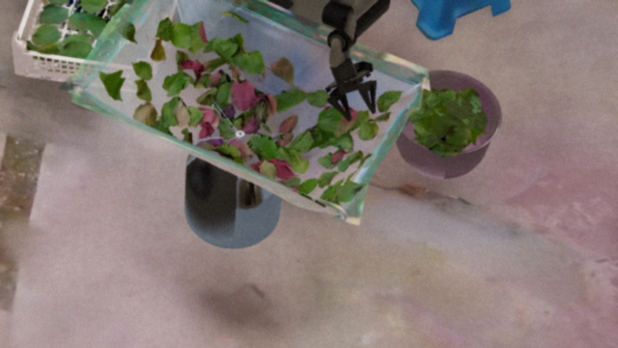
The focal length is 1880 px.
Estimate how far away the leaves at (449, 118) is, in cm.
529.6
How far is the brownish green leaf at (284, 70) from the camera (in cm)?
481.3
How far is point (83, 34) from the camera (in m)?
5.058
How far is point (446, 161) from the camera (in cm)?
505.0
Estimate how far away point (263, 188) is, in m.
4.796
